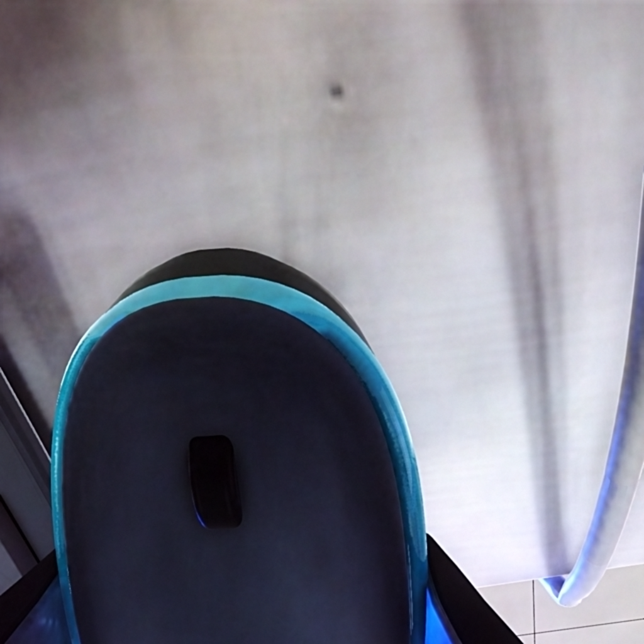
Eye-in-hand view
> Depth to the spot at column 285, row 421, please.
~7.5 cm
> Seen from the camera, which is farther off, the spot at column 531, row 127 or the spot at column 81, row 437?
the spot at column 531, row 127
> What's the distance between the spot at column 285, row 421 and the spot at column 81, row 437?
~2.8 cm
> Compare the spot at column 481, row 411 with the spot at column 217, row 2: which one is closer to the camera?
the spot at column 217, row 2
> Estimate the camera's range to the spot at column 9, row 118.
~11.8 cm
